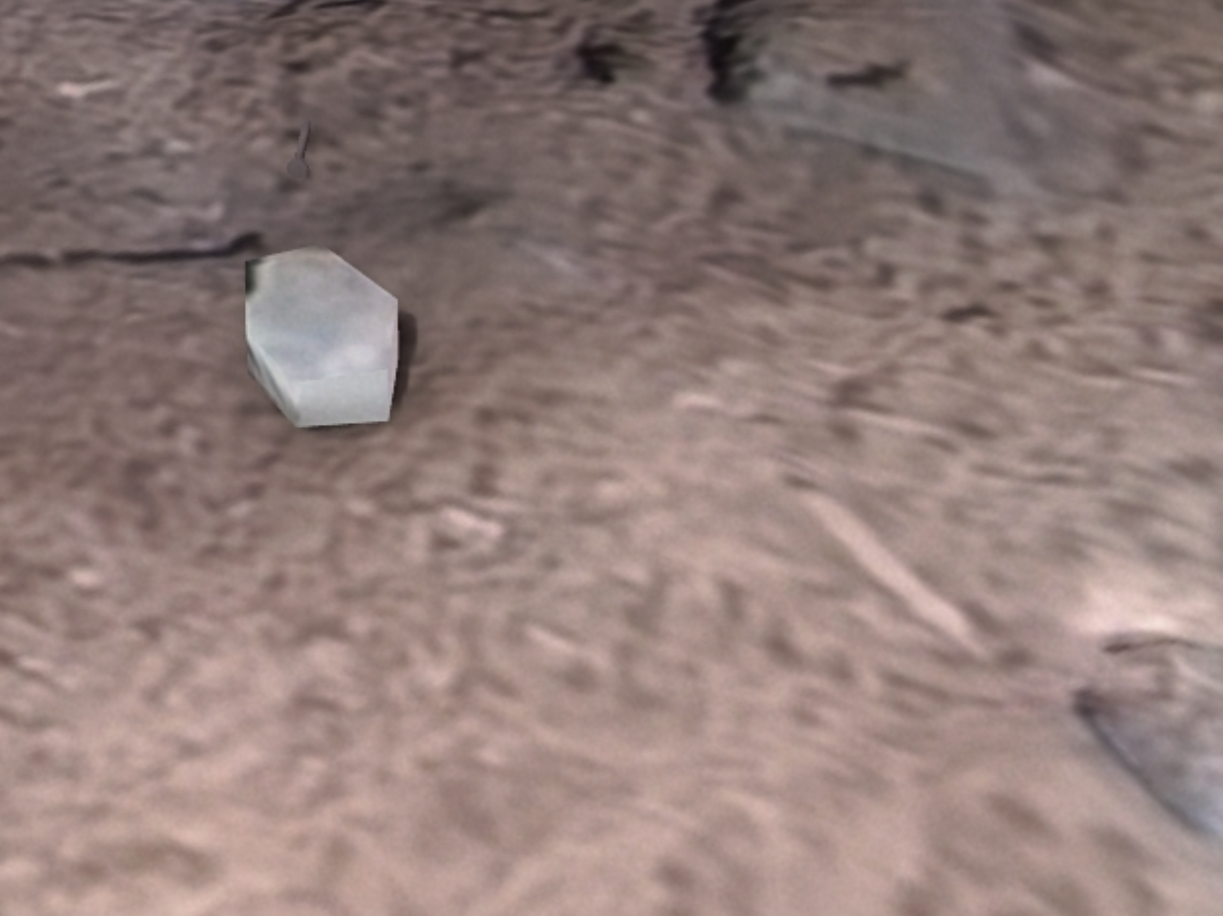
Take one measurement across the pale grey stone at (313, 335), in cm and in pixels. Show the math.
Real span ≈ 3.3 cm
Opposite edges: (247, 335), (397, 335)
Span in the image = 397 − 247 = 150 px
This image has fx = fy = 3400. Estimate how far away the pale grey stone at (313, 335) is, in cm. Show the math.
Depth = focal length × real span / span in the image = 3400 × 3.3 / 150 = 74.8 cm
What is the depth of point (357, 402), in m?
0.724
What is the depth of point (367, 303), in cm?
73.6
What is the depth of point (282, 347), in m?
0.728
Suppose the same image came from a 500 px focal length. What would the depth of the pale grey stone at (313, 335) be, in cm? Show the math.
Depth = focal length × real span / span in the image = 500 × 3.3 / 150 = 11.0 cm
